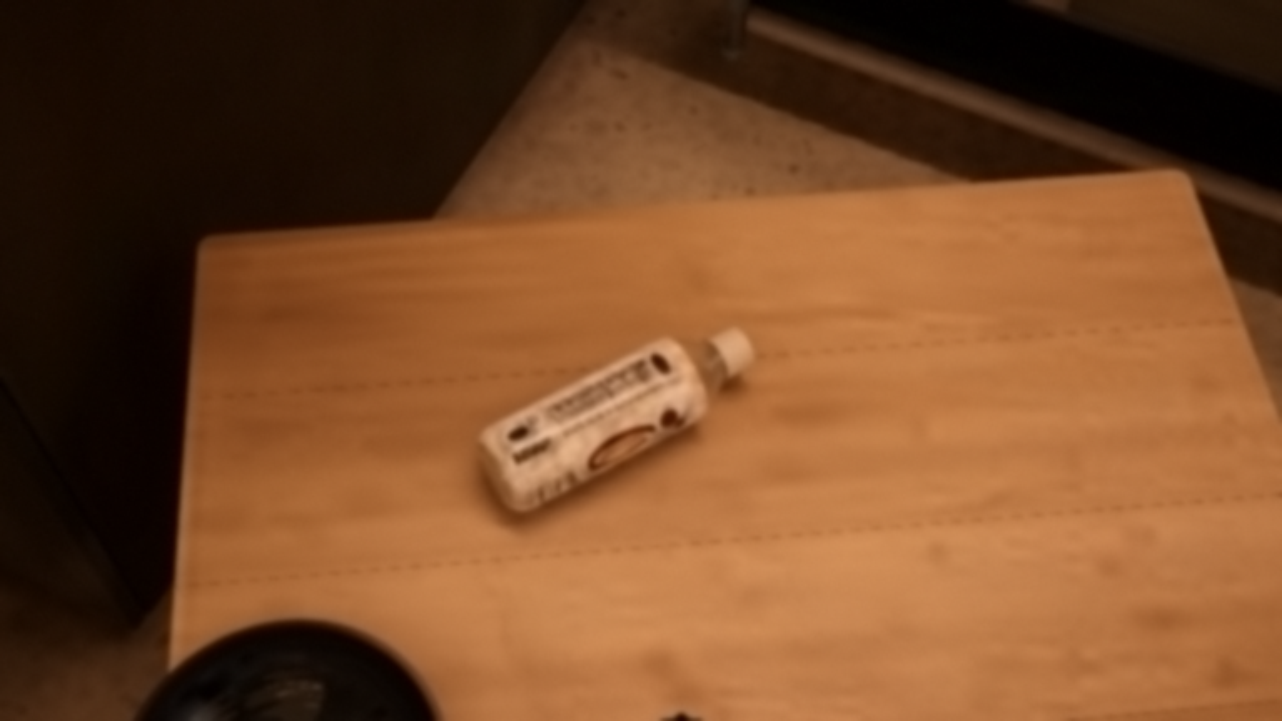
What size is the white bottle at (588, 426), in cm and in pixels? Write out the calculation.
Real span: about 18.9 cm
Endpoints: (487, 479), (722, 357)
Span in pixels = sqrt((722 - 487)^2 + (479 - 357)^2) = 265 px
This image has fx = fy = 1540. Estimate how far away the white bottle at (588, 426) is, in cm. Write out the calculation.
Depth = focal length * real span / span in pixels = 1540 * 18.9 / 265 = 109.8 cm
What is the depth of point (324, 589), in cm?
106.2
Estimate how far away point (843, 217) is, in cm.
124.3
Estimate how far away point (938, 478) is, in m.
1.12
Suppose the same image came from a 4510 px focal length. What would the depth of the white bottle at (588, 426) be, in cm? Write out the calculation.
Depth = focal length * real span / span in pixels = 4510 * 18.9 / 265 = 321.7 cm
